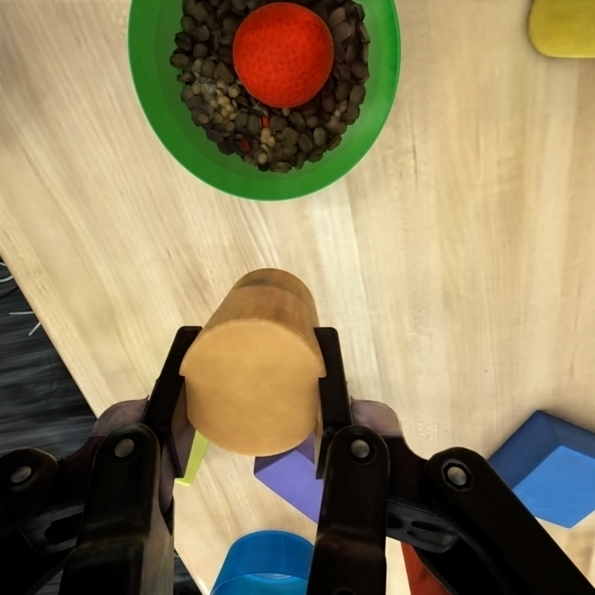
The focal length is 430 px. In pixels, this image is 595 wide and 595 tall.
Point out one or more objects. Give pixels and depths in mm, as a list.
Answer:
- light orange cylinder block (240, 361): 107 mm

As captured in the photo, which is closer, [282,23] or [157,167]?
[282,23]

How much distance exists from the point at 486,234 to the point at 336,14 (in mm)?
158

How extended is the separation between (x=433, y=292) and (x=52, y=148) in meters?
0.26

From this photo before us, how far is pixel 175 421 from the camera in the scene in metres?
0.10

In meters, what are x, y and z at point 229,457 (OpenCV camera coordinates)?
(-0.060, 0.141, 0.382)

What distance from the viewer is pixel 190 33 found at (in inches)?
8.32

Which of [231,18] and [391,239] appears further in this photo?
[391,239]

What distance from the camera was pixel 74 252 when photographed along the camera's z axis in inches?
11.36

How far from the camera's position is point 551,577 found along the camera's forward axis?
2.73 inches

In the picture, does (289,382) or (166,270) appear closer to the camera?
(289,382)

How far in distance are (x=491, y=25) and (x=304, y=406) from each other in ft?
0.74

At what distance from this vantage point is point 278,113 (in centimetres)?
22.3

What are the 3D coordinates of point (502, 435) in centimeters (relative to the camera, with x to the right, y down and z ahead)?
(17.3, 11.6, 36.4)

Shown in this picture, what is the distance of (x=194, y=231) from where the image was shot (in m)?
0.28

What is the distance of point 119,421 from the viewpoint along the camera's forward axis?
0.10 meters

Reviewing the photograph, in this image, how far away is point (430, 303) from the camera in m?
0.30

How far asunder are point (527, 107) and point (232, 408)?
0.781 ft
